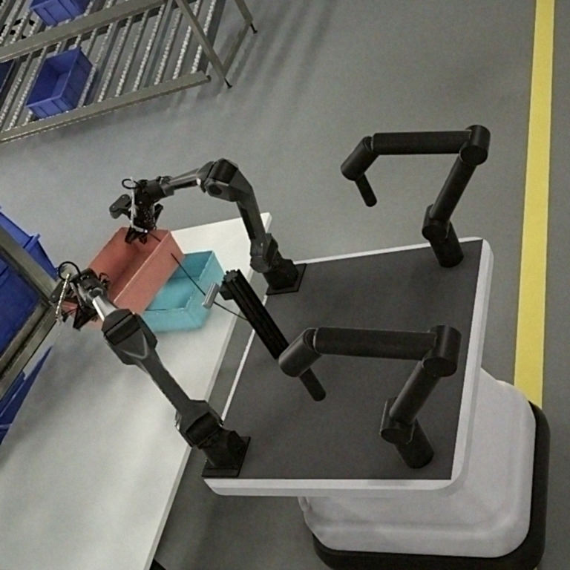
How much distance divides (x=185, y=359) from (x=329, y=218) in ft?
5.175

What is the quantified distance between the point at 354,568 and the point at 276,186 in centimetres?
220.9

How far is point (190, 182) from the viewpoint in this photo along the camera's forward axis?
7.022 ft

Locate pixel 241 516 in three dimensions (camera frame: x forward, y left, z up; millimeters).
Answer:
(2765, 148, -789)

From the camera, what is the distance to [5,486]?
2270 mm

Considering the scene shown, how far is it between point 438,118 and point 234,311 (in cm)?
197.7

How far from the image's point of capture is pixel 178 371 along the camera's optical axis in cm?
229.4

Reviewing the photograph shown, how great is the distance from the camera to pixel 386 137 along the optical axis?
6.209 feet

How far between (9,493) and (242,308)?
859 mm

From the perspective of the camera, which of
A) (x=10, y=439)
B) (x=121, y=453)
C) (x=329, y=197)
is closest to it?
(x=121, y=453)

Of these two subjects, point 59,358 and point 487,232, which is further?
point 487,232

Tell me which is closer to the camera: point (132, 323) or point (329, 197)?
point (132, 323)

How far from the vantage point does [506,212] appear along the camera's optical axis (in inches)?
127.68

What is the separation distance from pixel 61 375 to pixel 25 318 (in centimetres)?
32.1

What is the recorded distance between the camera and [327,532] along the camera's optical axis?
7.535 feet

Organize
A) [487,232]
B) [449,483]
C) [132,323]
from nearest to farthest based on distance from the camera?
1. [449,483]
2. [132,323]
3. [487,232]

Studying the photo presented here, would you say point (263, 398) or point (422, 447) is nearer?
point (422, 447)

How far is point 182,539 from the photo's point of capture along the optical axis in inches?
110.35

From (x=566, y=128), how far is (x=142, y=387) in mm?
2183

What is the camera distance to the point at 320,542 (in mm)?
2396

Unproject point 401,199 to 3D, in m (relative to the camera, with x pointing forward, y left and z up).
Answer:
(3.595, -0.515, 0.380)

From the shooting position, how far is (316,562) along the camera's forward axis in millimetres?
2516

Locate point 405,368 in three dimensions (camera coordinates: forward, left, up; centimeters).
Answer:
(195.2, -29.0, -20.1)
